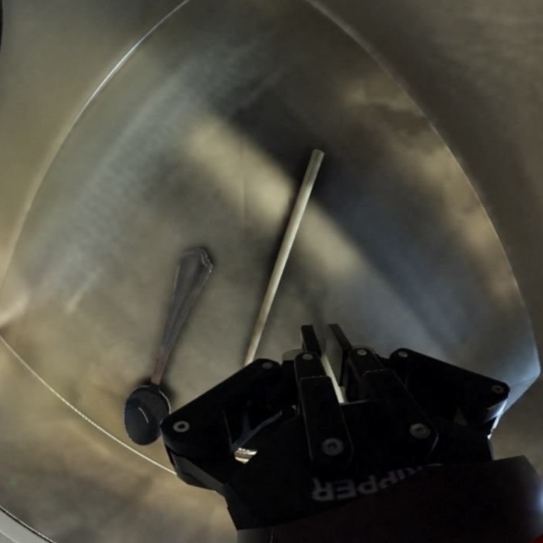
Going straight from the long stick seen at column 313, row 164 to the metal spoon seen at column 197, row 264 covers 0.09 m.
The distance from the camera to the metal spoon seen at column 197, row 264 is 0.17 m.
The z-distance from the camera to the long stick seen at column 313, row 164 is 0.15 m.
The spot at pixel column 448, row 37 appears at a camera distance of 0.08 m.
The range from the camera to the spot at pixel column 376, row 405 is 0.08 m.
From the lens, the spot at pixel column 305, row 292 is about 0.19 m away.
